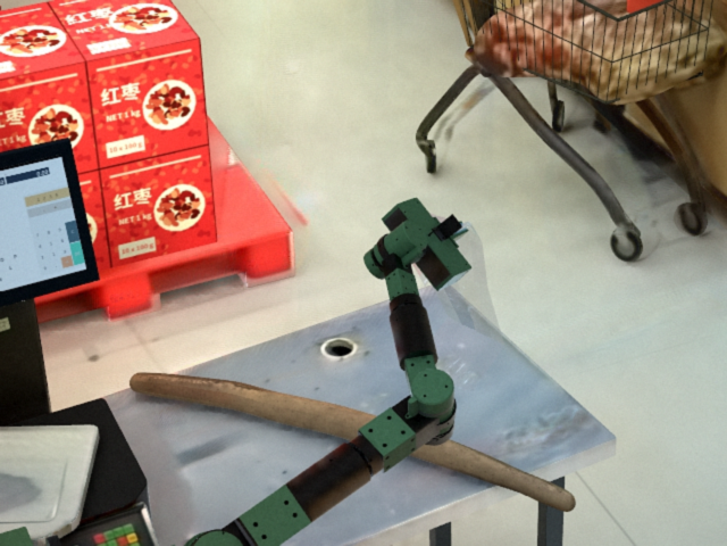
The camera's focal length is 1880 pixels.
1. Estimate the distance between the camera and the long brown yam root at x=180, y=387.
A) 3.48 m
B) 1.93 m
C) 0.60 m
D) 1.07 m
A)
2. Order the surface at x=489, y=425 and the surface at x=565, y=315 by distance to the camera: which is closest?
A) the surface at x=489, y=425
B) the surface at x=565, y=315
A)
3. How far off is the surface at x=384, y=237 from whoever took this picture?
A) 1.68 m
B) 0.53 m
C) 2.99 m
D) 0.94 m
C)
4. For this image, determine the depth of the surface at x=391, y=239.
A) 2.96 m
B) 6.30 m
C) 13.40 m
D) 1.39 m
A)
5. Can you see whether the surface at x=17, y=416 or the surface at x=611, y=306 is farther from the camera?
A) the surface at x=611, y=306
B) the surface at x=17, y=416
A)
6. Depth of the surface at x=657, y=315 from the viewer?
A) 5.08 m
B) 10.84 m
A)
